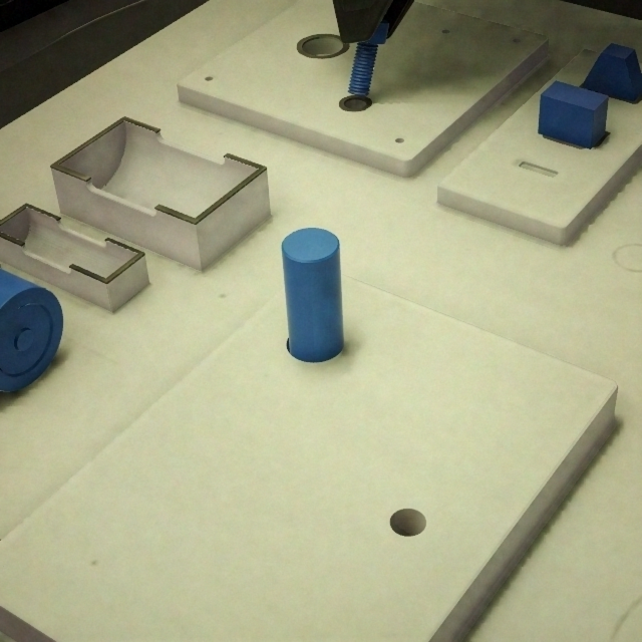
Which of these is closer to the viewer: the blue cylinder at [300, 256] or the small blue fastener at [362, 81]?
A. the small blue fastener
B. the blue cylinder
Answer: B
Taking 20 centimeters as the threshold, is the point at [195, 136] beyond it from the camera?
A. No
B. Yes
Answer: B
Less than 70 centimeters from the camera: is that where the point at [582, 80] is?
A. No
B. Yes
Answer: B
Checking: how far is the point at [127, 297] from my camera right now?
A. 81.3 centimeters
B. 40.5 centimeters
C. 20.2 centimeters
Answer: B
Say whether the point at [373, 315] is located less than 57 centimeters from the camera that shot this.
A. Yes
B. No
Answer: A
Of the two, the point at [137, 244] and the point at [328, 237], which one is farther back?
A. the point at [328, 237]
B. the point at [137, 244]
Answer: B
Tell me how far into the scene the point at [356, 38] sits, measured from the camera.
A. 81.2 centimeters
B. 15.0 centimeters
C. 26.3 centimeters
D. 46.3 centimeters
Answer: D
